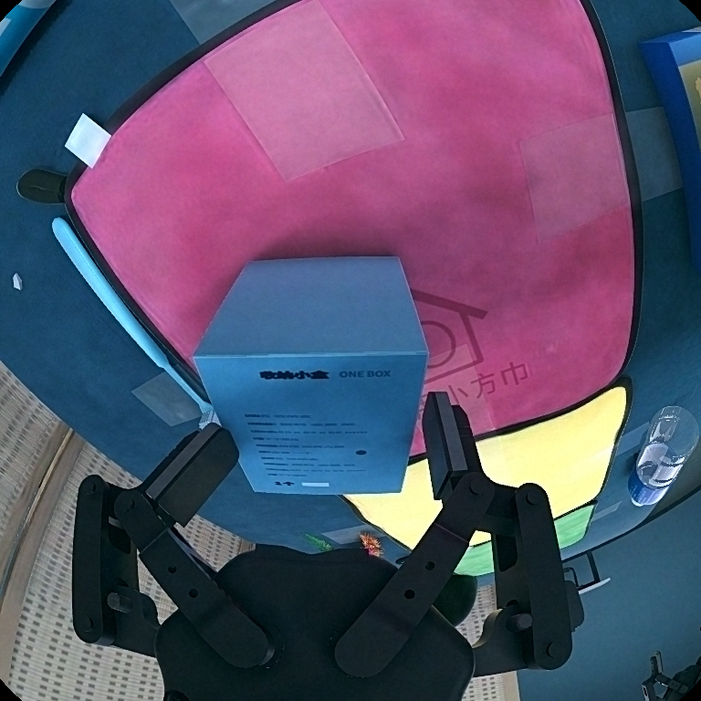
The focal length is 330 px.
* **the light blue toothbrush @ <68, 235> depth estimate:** 12.8 cm.
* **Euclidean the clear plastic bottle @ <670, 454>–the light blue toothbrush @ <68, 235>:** 50.4 cm.
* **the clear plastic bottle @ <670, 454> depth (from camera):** 20.5 cm.
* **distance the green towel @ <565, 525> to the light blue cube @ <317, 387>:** 56.2 cm.
